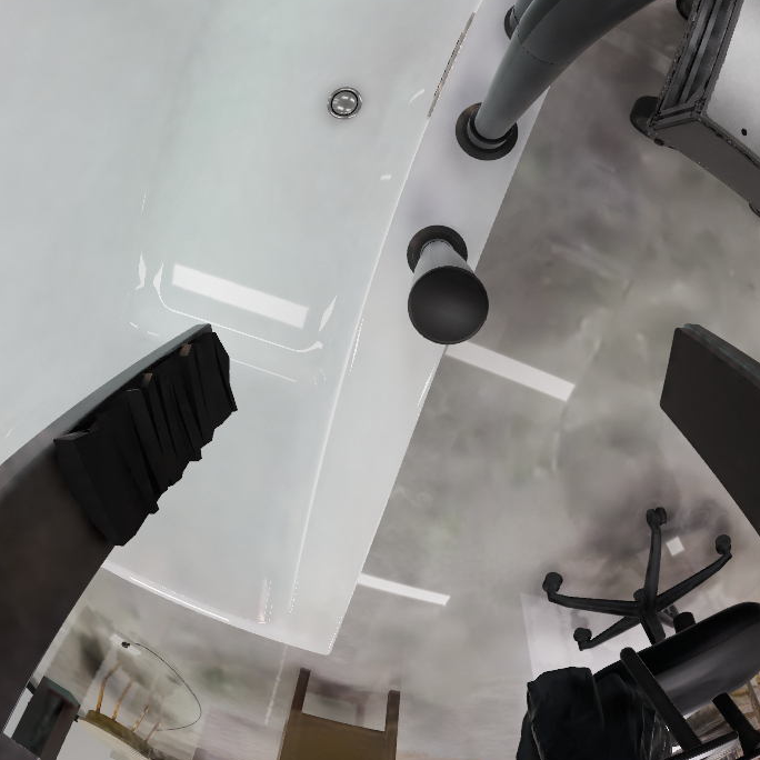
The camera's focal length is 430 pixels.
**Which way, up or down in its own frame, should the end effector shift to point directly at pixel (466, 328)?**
Down.

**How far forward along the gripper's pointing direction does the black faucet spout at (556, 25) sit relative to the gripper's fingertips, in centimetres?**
4.3 centimetres.

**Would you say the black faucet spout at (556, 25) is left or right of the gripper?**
Right.

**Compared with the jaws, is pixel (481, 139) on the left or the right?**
Right.

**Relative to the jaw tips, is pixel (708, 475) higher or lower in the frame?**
Lower.

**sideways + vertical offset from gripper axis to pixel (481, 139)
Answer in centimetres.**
Right 2.3 centimetres / up 7.3 centimetres.

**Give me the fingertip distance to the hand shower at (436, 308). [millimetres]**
66 millimetres.

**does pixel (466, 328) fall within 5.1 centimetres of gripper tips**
No.

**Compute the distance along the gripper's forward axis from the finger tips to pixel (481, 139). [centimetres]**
22.5 centimetres.

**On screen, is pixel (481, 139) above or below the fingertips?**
Above.

